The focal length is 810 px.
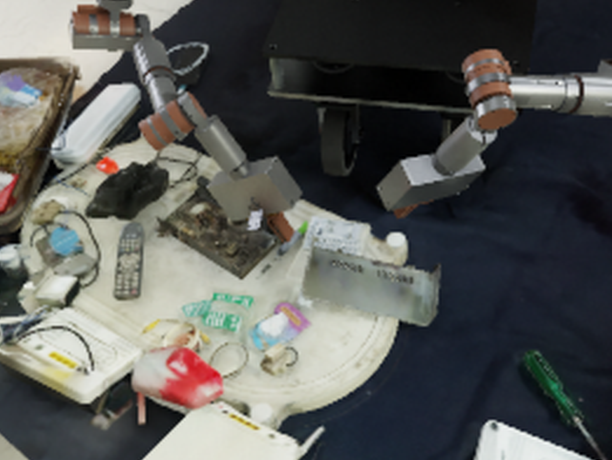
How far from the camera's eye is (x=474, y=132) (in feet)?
3.715

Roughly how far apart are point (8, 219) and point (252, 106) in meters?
0.633

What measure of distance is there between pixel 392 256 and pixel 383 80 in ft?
1.110

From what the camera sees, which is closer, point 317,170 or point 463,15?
point 463,15

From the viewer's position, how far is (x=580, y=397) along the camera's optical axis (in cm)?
139.4

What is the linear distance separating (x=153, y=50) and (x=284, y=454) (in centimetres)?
72.8

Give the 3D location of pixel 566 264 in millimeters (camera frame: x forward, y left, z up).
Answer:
(1578, -505, -67)

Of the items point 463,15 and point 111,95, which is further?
point 111,95

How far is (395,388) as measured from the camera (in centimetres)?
144.0

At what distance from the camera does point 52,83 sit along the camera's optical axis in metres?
1.973

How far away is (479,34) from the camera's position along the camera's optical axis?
143.5 cm

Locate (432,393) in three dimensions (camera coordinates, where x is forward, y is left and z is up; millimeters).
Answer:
(1427, -224, -289)

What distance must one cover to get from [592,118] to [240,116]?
80.8 centimetres

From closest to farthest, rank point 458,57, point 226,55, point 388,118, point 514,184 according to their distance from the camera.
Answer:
point 458,57, point 514,184, point 388,118, point 226,55

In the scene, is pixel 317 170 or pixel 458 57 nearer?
pixel 458 57

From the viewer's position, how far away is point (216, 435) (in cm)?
131.4

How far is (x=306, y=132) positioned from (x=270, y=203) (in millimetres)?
551

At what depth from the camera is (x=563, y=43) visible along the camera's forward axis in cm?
200.4

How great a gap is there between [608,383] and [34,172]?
4.019 feet

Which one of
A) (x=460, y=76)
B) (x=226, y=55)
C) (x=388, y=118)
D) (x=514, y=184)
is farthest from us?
(x=226, y=55)

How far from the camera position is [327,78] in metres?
1.540

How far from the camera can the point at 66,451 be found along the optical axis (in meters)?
1.423

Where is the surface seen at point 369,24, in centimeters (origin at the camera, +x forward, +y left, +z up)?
(148.5, -11.5, 37.3)
